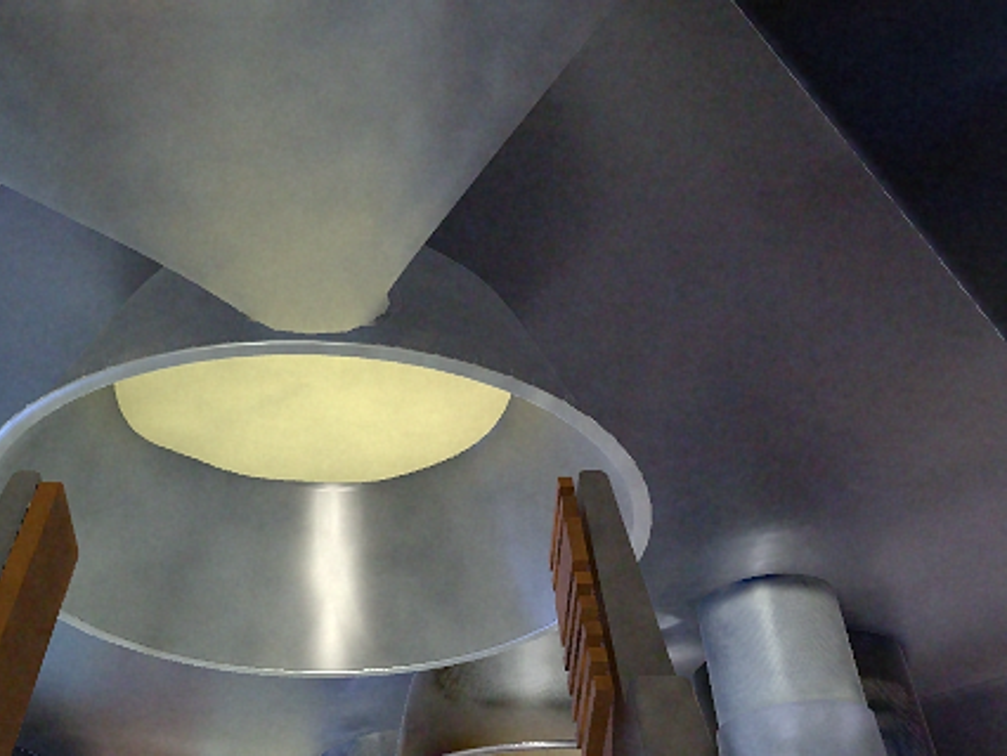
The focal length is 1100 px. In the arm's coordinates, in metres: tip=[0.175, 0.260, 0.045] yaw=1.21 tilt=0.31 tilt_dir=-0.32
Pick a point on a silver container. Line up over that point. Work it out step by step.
Silver container: at (802, 620)
Going straight down, the gripper lands at: (319, 332)
Gap right in the image ≈ 0.181 m
Gap up in the image ≈ -0.289 m
Image right, in the arm's axes = (cos(yaw), sin(yaw)) = (cos(1.21), sin(1.21)) = (0.353, 0.936)
Image up, in the arm's axes = (-sin(yaw), cos(yaw)) = (-0.936, 0.353)
Move = gap right · image right + gap up · image up = 0.181 · (0.353, 0.936) + (-0.289) · (-0.936, 0.353) = (0.334, 0.067) m
Goal = tip + move = (0.175, 0.260) + (0.334, 0.067) = (0.509, 0.327) m
Length of the move = √(0.334² + 0.067²) = 0.341 m
Lined up before moving (within 0.02 m)? 0.341 ≥ 0.02, so no
